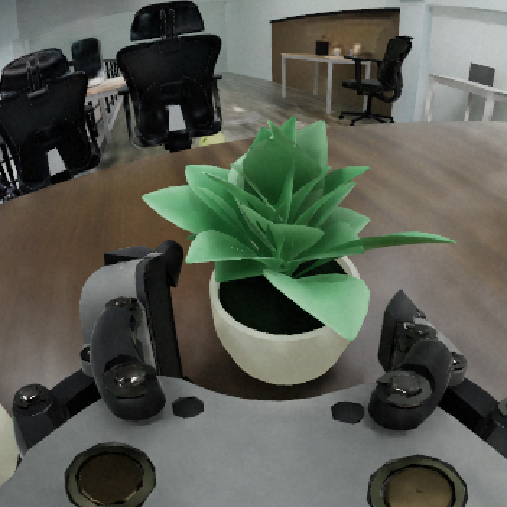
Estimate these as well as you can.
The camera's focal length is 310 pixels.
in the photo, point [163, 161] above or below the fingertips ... Above.
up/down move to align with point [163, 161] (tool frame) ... 0.08 m up.
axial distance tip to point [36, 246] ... 0.08 m.
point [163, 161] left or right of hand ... Left.
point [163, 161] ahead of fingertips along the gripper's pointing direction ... 0.23 m.
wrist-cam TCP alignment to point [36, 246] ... 0.22 m left, 0.01 m up.
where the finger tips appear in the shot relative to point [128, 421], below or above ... Above.
